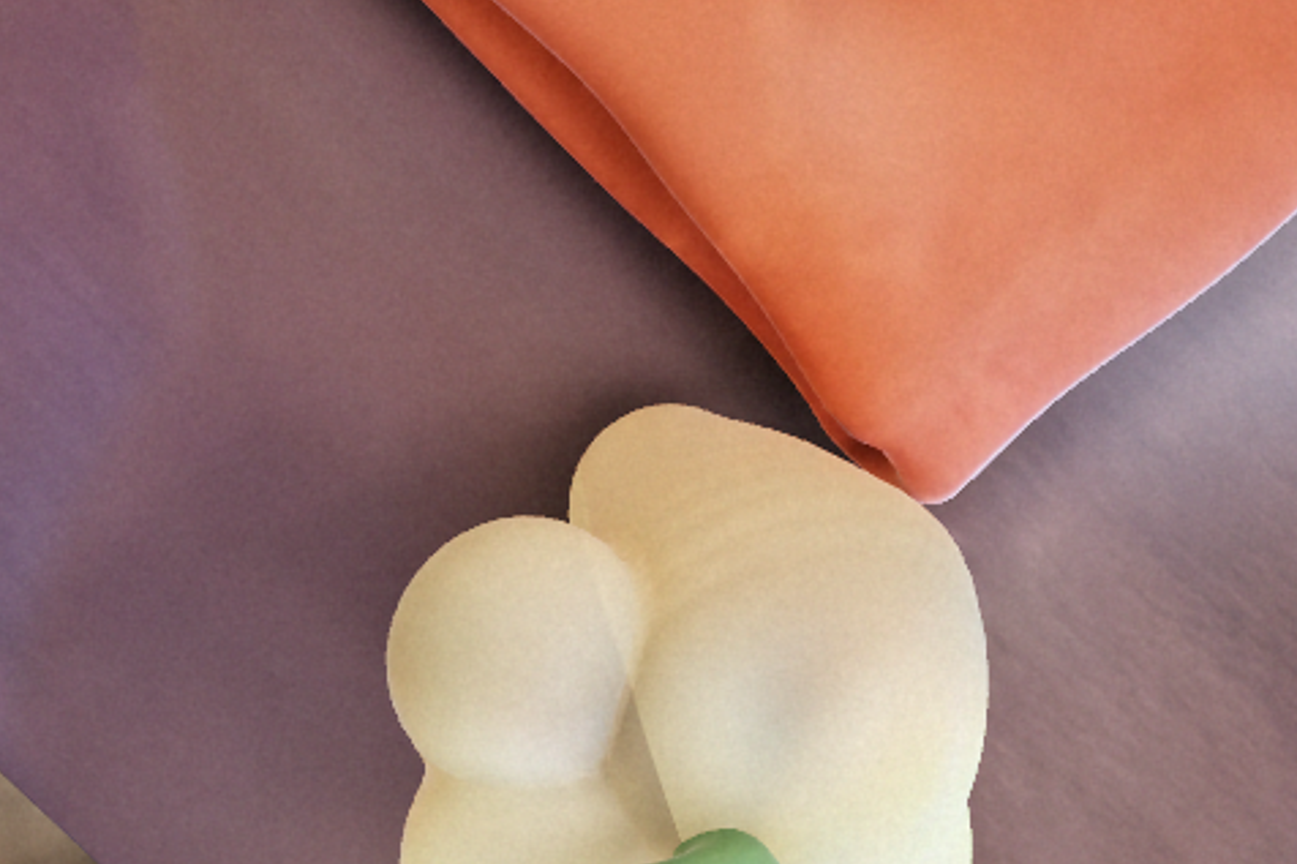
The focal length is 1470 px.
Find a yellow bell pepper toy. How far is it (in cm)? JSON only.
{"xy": [709, 652], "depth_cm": 10.4}
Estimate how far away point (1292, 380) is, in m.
0.155
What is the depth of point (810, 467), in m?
0.119
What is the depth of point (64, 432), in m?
0.153
